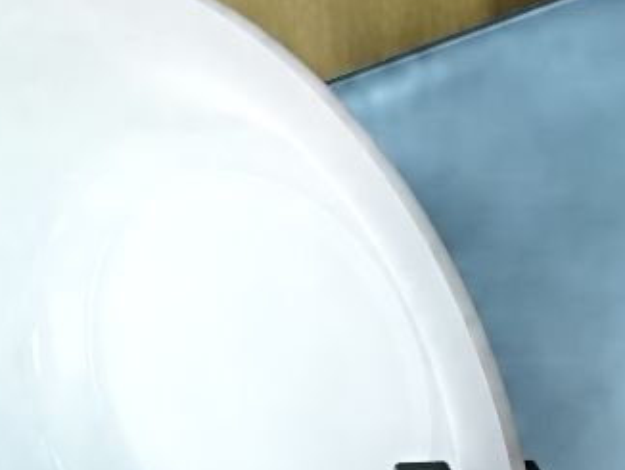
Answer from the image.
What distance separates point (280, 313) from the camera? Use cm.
I'd say 21.1 cm.

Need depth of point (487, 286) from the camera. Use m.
Somewhere near 0.227 m.

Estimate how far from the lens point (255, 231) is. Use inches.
I'd say 8.3 in.

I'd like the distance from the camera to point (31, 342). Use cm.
It's roughly 24.3 cm from the lens.

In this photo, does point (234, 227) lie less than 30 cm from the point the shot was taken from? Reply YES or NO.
YES

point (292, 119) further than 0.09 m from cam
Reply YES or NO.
YES

